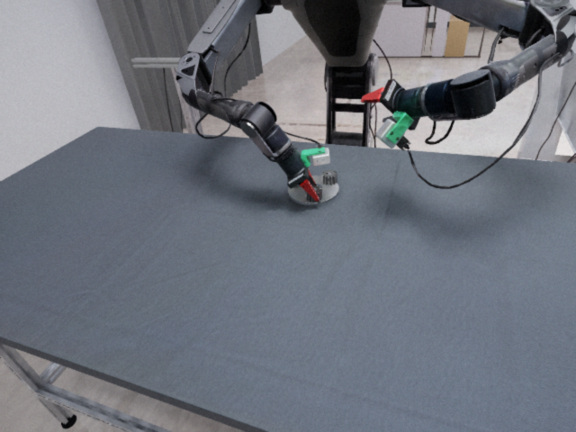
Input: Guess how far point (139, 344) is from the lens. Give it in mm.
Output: 656
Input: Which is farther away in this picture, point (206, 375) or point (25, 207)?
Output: point (25, 207)
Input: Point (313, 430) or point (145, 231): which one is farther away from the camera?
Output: point (145, 231)
